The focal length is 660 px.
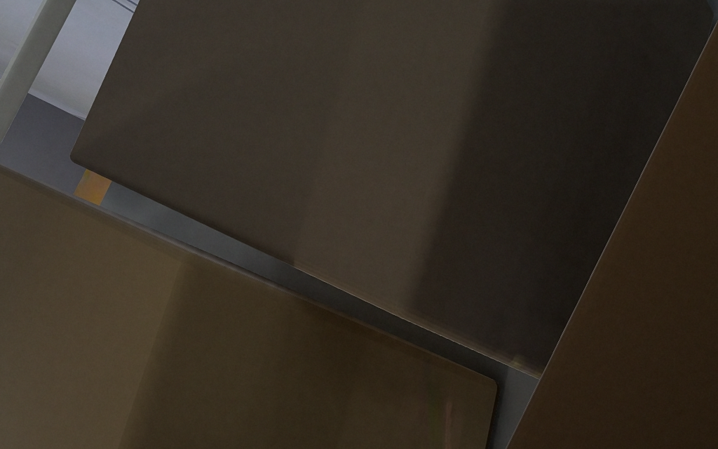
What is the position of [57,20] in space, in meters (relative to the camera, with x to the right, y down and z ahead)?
(-0.283, -0.191, 0.623)

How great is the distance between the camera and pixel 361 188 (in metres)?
0.224

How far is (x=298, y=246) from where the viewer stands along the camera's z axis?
0.233m

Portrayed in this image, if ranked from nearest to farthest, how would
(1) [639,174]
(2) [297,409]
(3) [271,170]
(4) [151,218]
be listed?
1. (2) [297,409]
2. (3) [271,170]
3. (1) [639,174]
4. (4) [151,218]

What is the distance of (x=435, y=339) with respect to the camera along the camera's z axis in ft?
1.233

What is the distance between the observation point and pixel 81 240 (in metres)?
0.247

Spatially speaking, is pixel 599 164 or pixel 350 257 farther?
pixel 599 164

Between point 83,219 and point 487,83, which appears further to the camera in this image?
point 83,219

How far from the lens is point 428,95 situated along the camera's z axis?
8.68 inches

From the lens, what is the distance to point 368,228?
8.47 inches

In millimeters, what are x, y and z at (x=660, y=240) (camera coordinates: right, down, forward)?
(62, 3, 136)

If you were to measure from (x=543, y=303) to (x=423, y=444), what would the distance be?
8.8 centimetres

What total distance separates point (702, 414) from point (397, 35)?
0.544ft

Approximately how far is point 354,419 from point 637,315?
14.8cm

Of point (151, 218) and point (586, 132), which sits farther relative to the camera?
point (151, 218)

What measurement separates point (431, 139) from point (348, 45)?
0.067 meters

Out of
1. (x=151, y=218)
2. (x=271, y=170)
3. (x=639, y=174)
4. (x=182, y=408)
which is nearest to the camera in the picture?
(x=182, y=408)

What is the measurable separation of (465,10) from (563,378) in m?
0.135

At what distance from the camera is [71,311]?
23.3 centimetres

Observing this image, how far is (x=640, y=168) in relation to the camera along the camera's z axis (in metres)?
0.297

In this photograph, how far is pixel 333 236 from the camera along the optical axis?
22.4 centimetres

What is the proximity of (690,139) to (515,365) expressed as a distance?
4.88 inches

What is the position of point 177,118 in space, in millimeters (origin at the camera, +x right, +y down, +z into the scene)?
(-87, -51, 318)
